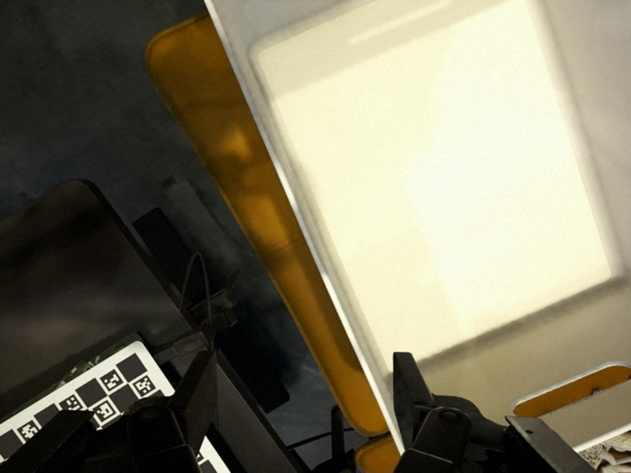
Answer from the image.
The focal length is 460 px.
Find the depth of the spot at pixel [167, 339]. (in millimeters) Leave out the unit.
453
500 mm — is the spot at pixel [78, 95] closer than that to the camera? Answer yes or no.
no
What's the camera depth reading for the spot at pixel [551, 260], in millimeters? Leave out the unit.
459
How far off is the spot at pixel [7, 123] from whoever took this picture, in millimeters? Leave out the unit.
1111
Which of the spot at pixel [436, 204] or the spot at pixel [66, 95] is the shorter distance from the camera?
spot at pixel [436, 204]
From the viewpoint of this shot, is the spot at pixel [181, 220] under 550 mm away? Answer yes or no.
no
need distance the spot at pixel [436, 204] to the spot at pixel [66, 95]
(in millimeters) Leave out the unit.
1027
